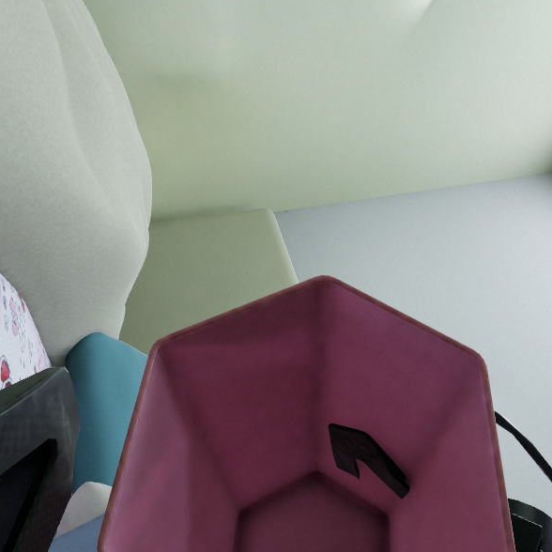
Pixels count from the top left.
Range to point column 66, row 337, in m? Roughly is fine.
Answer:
about 1.28 m
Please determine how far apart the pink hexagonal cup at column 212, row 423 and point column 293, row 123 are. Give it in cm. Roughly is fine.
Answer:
about 193 cm
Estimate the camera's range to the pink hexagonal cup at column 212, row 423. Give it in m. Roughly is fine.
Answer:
about 0.14 m
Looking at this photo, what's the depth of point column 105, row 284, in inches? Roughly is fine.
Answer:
about 48 in
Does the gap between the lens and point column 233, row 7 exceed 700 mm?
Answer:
yes
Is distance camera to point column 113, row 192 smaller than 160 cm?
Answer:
yes
